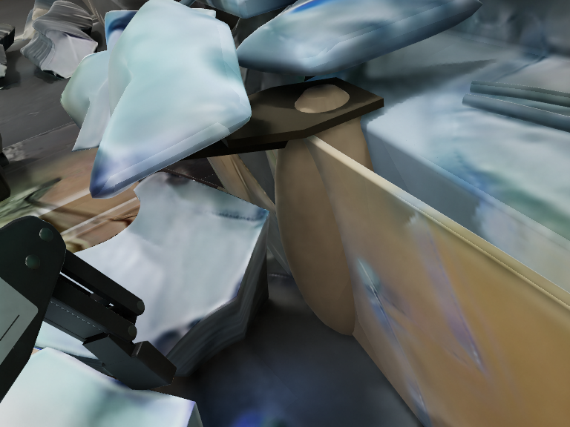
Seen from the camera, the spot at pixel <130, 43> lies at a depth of one hundred seventy-three millimetres.
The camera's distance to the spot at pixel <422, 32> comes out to one hundred ninety-three millimetres.
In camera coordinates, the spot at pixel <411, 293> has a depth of one hundred sixty-eight millimetres.
